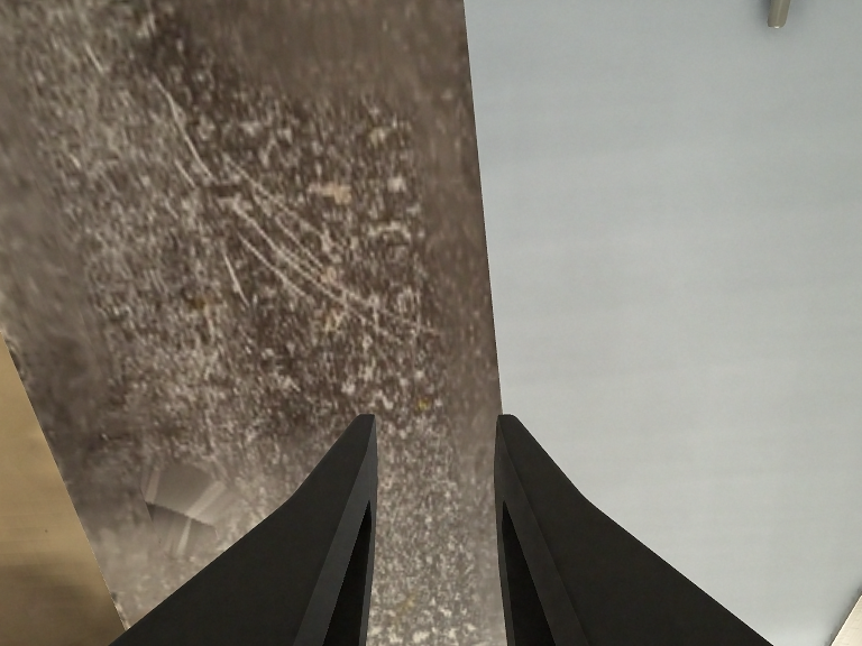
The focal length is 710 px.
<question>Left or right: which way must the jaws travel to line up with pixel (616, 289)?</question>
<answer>Right</answer>
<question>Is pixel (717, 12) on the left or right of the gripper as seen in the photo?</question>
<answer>Right</answer>
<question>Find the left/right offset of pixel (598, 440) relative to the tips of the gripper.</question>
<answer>Right by 59 mm</answer>
